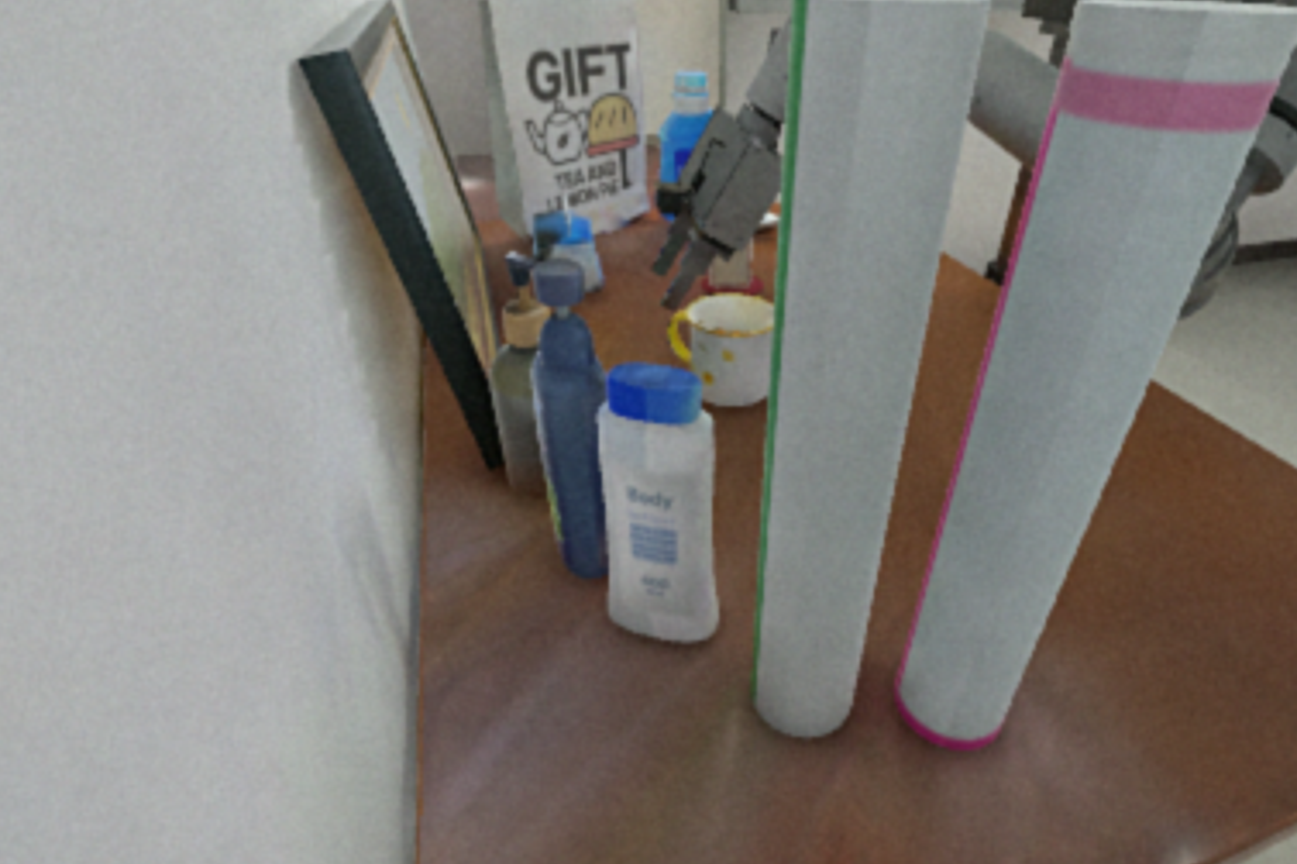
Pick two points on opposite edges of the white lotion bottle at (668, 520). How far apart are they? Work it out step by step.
Real span ~ 6.7 cm
Endpoints: (606, 522), (711, 520)
Span in pixels = sqrt((711 - 606)**2 + (522 - 520)**2) = 105 px
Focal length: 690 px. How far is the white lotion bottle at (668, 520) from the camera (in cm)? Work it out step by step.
Distance = focal length * real span / span in pixels = 690 * 6.7 / 105 = 44.0 cm
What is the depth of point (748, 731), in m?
0.431
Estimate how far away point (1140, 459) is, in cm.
67.3
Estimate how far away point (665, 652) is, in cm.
47.8
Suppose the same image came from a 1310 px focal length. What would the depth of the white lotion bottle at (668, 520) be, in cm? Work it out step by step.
Distance = focal length * real span / span in pixels = 1310 * 6.7 / 105 = 83.6 cm
